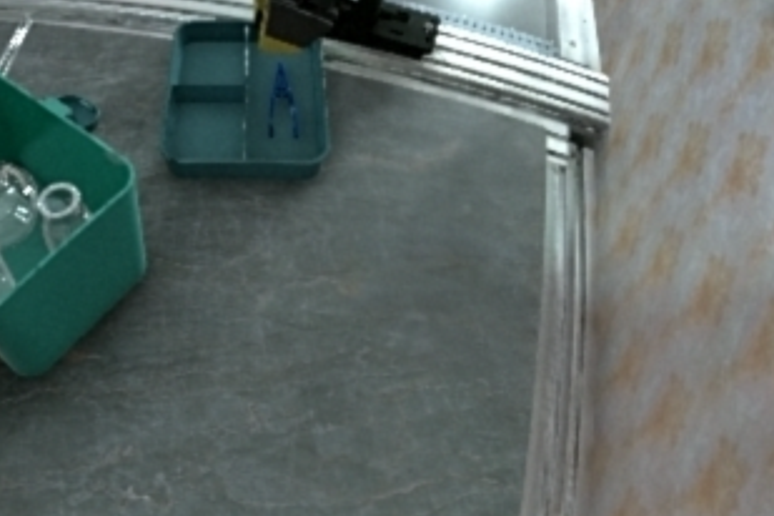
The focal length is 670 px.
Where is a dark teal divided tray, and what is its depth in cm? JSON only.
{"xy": [236, 81], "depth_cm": 65.7}
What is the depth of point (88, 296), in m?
0.49
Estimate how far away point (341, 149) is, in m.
0.63
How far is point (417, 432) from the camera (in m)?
0.51
